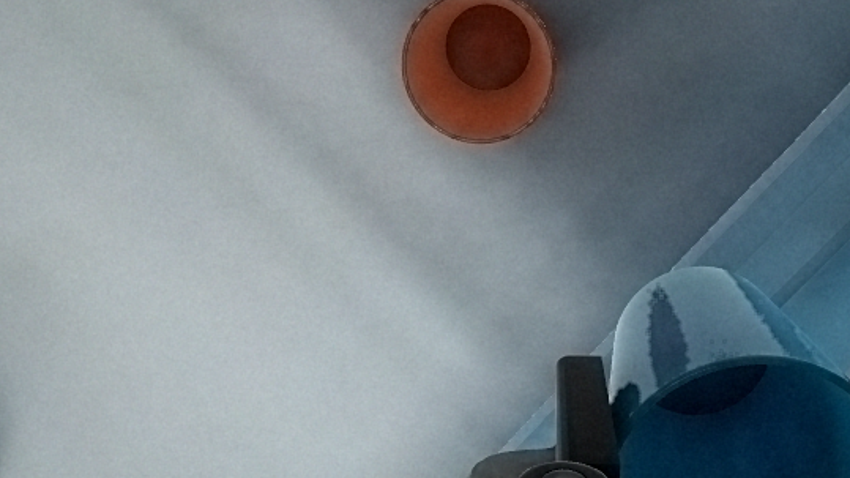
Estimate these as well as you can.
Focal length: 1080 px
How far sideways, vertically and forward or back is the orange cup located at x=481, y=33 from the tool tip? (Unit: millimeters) Left by 44 mm, then up by 37 mm, then forward by 187 mm.
